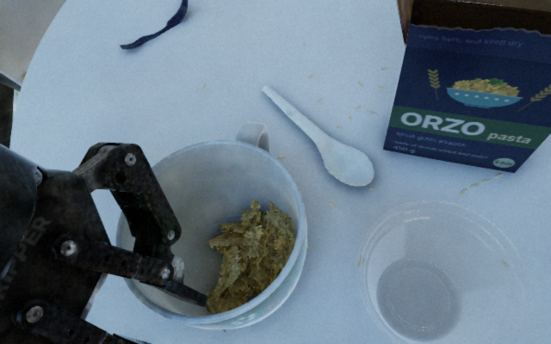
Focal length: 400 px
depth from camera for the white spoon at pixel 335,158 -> roughly 14.1 inches
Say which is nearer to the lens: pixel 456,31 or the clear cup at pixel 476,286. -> pixel 456,31
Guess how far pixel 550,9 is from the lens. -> roughly 9.6 inches
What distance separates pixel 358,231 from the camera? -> roughly 12.9 inches
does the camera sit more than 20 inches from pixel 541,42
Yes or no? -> no
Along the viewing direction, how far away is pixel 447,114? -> roughly 11.5 inches
